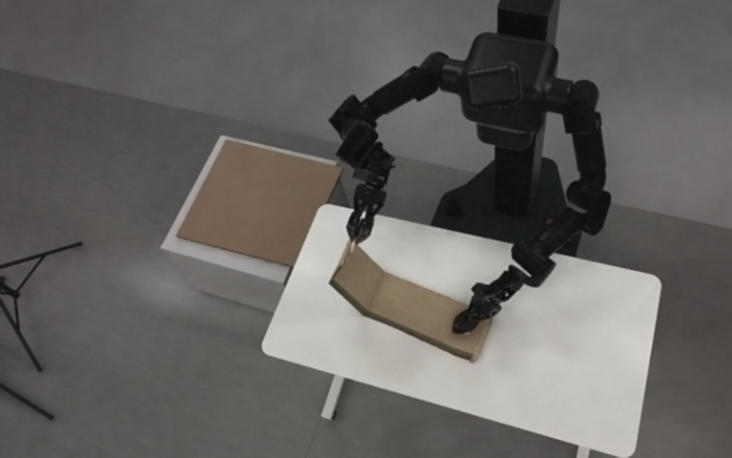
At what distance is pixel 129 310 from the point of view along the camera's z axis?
11.205 feet

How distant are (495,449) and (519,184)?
1067mm

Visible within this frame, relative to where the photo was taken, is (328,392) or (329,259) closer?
(329,259)

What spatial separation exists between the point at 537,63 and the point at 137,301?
2.269 meters

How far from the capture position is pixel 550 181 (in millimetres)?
3060

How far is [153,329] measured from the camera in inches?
131.77

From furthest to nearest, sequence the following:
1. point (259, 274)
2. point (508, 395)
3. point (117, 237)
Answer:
point (117, 237) > point (259, 274) > point (508, 395)

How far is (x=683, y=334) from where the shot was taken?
9.769 feet

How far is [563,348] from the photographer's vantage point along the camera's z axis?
2214 mm

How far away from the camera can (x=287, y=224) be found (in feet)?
9.733

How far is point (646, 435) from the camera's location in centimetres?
280.7

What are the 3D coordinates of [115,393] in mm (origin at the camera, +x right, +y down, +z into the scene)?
(-1130, 743, 3219)

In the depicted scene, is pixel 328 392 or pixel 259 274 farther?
pixel 328 392

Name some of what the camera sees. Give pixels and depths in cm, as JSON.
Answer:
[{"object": "white box", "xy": [219, 279], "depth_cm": 312.5}, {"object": "brown board", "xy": [249, 215], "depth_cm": 301.7}, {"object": "long brown strip", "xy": [427, 322], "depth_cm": 231.8}]

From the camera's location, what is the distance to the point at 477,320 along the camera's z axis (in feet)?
7.301

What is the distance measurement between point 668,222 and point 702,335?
1.775 ft

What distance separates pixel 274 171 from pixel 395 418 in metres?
1.172

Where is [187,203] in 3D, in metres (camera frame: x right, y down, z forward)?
(-0.781, -0.110, 3.114)
